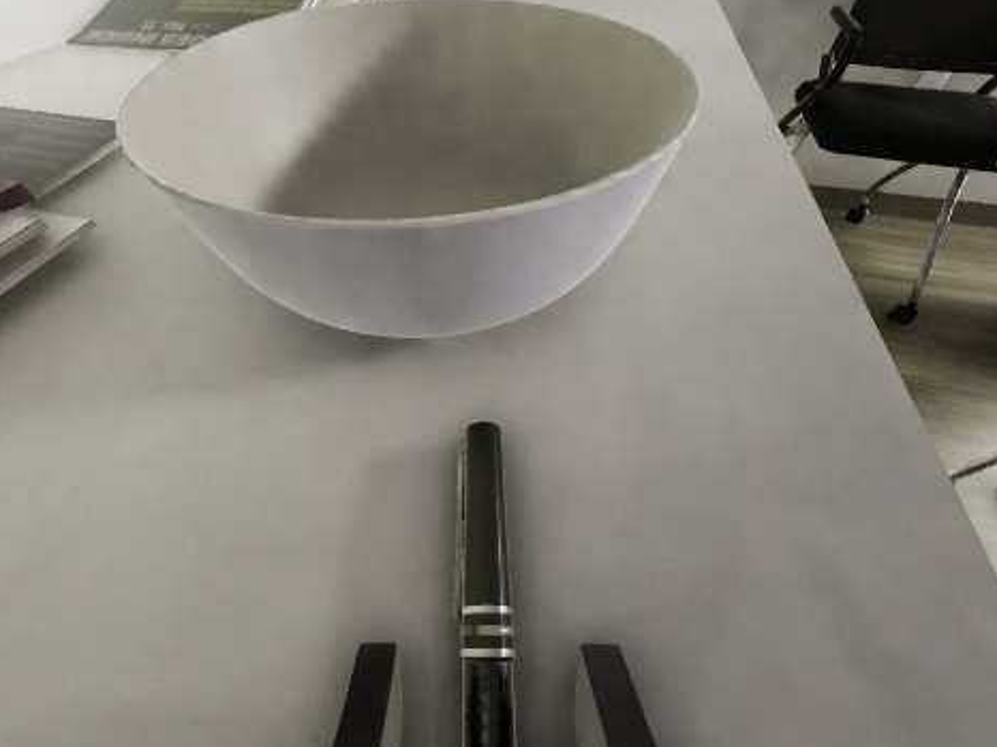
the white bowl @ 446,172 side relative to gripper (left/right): left
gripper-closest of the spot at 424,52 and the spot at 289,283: the spot at 289,283
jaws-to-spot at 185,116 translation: left 10.2 cm, up 12.6 cm, forward 8.9 cm
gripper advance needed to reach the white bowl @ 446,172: 15.5 cm
